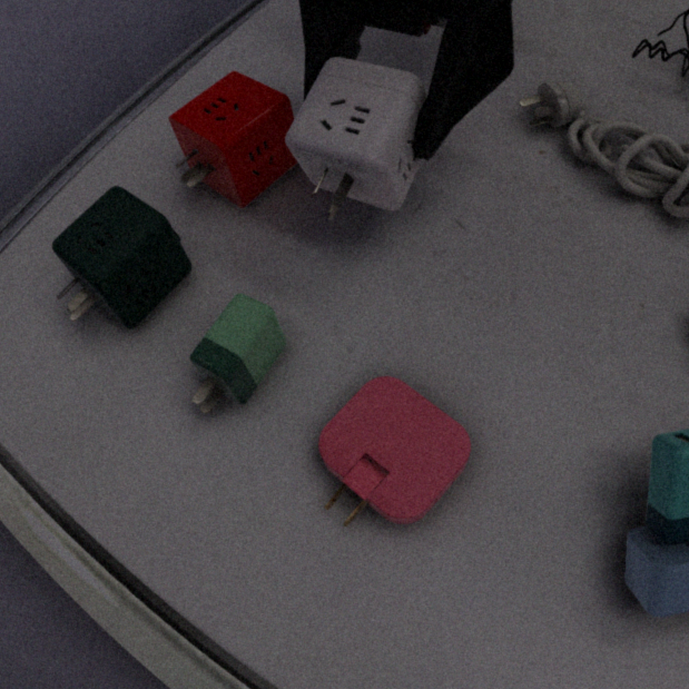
Query: Please report the distance between the lens and the white plug adapter @ 336,138.
[A] 150 millimeters
[B] 272 millimeters
[C] 491 millimeters
[D] 83 millimeters
Result: B
Query: Does the spot at 130,292 fall at a range of less than 200 millimeters from the camera?
[A] No
[B] Yes
Result: A
Query: Compute the depth of the red plug adapter @ 214,126 in camera coordinates.
[A] 342 millimeters
[B] 52 millimeters
[C] 98 millimeters
[D] 183 millimeters
Result: A
Query: Find out if the pink plug adapter @ 410,480 is farther than 500 millimeters from the camera
[A] Yes
[B] No
Result: B
Query: The dark green power adapter @ 145,255 and the spot at 6,294: which of them is farther from the lens?
[A] the spot at 6,294
[B] the dark green power adapter @ 145,255
Result: A
Query: Calculate the distance from the spot at 130,292 to the pink plug adapter @ 410,480.
[A] 302 millimeters
[B] 489 millimeters
[C] 186 millimeters
Result: C
Query: Given the spot at 661,600 and the spot at 535,368, return the one closer to the camera.
[A] the spot at 661,600
[B] the spot at 535,368
Result: A
